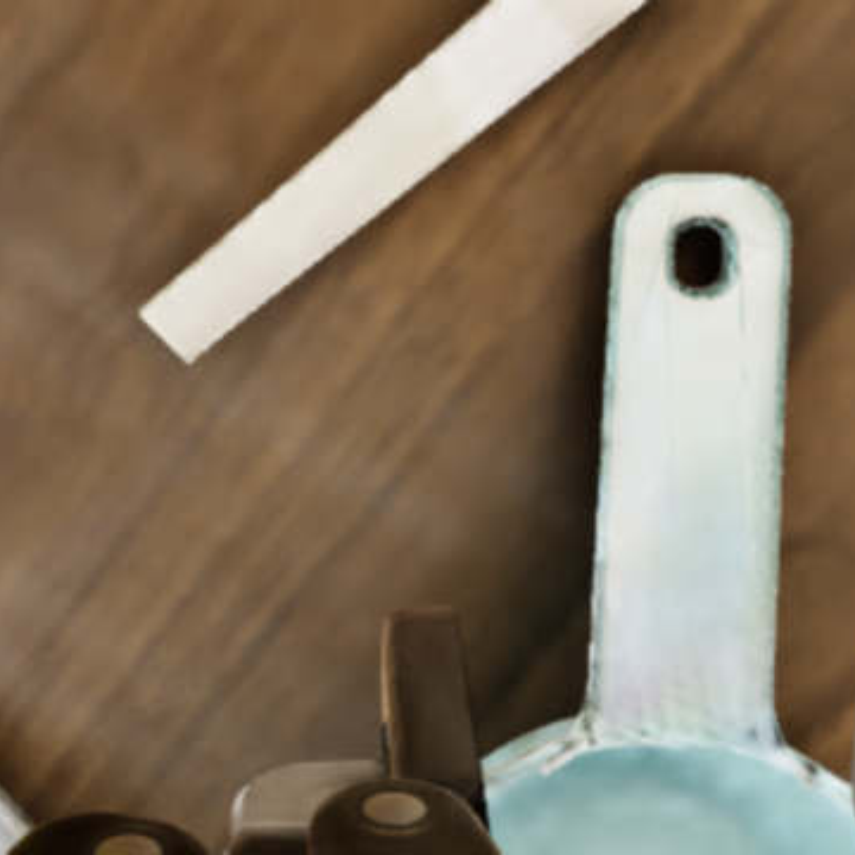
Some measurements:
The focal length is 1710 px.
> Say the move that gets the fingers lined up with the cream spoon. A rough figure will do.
Left by 1 inch / up by 2 inches
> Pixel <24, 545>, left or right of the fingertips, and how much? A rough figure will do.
Left by 3 inches
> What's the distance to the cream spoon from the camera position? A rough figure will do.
9 inches
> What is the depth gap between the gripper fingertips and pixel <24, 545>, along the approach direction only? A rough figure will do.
3 inches
